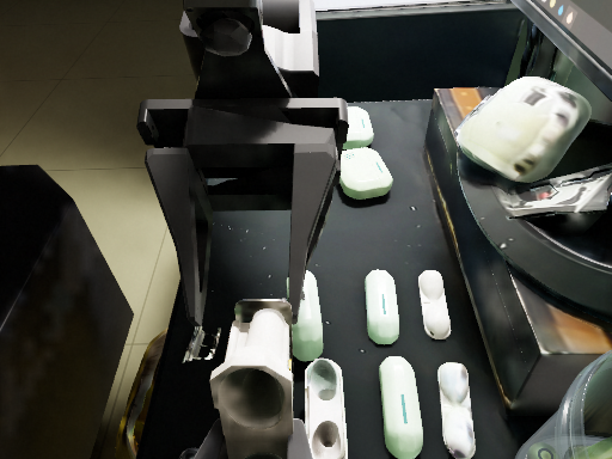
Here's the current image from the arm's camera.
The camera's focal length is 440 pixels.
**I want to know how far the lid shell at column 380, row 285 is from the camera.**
310 millimeters

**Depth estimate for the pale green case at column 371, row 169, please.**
392 millimeters

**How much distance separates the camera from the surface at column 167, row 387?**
276 millimeters

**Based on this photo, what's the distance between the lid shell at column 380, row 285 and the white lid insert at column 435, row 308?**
40 millimeters

